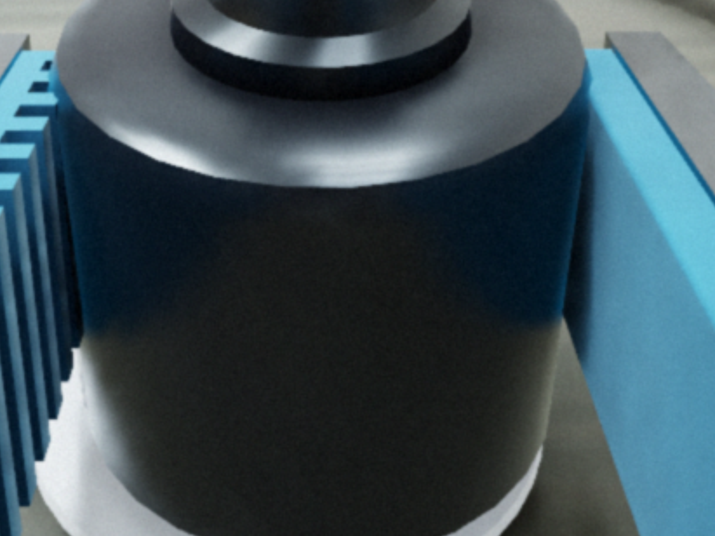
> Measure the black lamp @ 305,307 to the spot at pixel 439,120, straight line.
about 0.012 meters
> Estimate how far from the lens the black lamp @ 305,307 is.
about 0.071 meters
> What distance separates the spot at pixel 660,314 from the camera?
about 0.061 meters
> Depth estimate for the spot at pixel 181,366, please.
about 0.076 meters
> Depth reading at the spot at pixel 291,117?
about 0.070 meters
